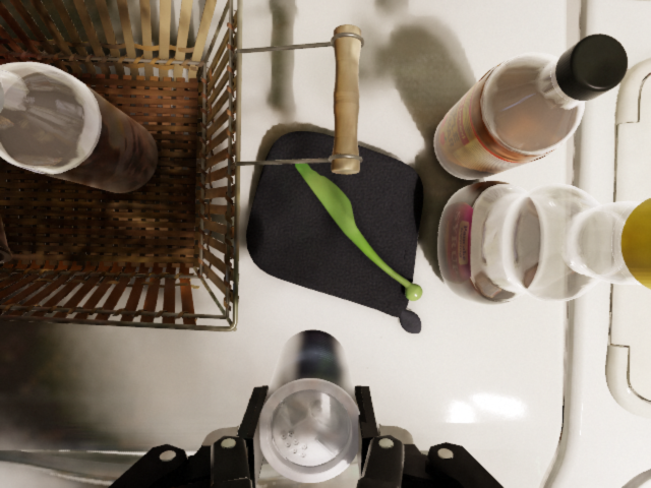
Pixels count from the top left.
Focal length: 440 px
### Checking: how far is the brown container at pixel (49,112) from my camera right now? I need it in cm.
24.8

### What's the z-distance of the spot at pixel (251,181) from the camera? I need it in cm.
40.3

### camera to the pepper shaker at pixel (317,444) distance pls
I need it in cm.
17.3

### For this image, determine the depth of the basket at pixel (348,101). I need it in cm.
28.6

### Range to the green utensil at pixel (339,215)? I need it in cm.
38.4

### Going by depth from the camera, is the dark cloth at pixel (309,247) the nearer one relative to the syrup bottle at pixel (488,243)? True or false?
false

### I need the actual distance from the pepper shaker at pixel (317,444) to the dark cloth at pixel (309,247), not the on-screen one. I need it in cm.
23.4

### Can you estimate how far the spot at pixel (251,181) is from the brown container at pixel (49,112)? I need it in cm.
17.9

